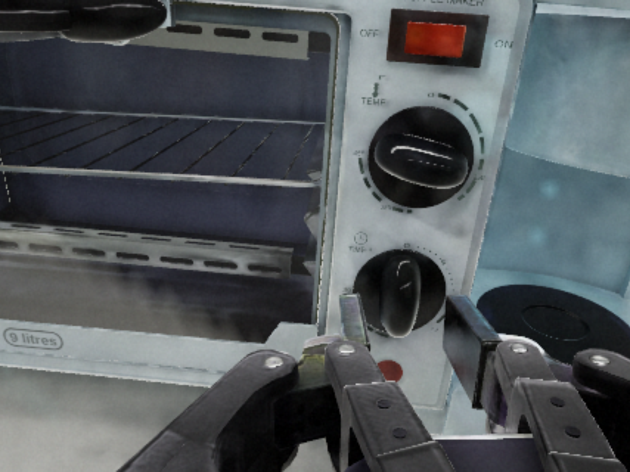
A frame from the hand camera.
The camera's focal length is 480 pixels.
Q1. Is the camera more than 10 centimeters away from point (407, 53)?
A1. yep

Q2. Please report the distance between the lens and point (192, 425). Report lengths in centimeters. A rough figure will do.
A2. The depth is 9 centimeters.

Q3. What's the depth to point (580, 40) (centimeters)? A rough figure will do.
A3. Point (580, 40) sits about 17 centimeters away.

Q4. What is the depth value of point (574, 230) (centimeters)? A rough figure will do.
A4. Looks like 30 centimeters.

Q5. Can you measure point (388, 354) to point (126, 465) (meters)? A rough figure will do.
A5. My estimate is 0.13 meters.

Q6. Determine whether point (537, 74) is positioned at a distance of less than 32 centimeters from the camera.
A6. yep

